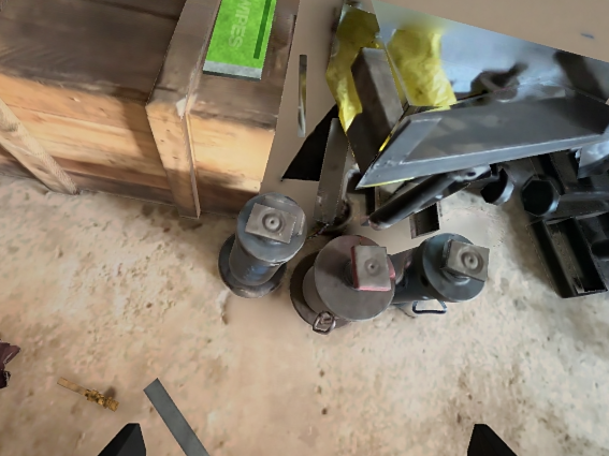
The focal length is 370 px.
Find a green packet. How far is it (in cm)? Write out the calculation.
Location: (244, 27)
Edge pixels: (218, 14), (271, 26)
Size in pixels = √((271 − 218)² + (26 − 14)²) = 54 px
Actual size ≈ 7.5 cm
Depth = focal length × actual size ÷ size in pixels = 370 × 7.5 ÷ 54 = 51.4 cm
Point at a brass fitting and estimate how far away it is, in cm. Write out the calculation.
Location: (109, 402)
Edge pixels: (57, 380), (117, 407)
Size in pixels = √((117 − 57)² + (407 − 380)²) = 66 px
Actual size ≈ 11.0 cm
Depth = focal length × actual size ÷ size in pixels = 370 × 11.0 ÷ 66 = 61.7 cm
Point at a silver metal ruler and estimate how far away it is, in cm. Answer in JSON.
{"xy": [177, 427], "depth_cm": 62.7}
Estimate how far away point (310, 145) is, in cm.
87.1
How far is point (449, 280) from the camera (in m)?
0.589
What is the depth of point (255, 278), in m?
0.681
